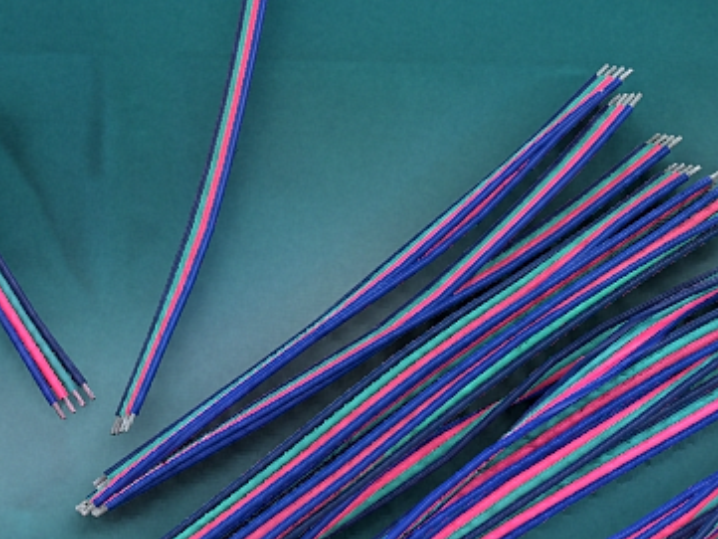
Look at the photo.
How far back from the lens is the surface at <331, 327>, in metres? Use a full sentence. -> The range from the camera to the surface at <331, 327> is 0.210 metres.
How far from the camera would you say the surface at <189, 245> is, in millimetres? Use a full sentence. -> In this image, the depth of the surface at <189, 245> is roughly 218 millimetres.
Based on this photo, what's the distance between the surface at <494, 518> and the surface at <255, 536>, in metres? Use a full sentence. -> A straight line from the surface at <494, 518> to the surface at <255, 536> would be 0.032 metres long.
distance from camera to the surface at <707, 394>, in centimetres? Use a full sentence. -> In camera coordinates, the surface at <707, 394> has a depth of 21.2 centimetres.
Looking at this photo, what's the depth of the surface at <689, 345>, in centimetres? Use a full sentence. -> The depth of the surface at <689, 345> is 21.2 centimetres.
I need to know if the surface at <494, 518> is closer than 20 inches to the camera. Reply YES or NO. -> YES
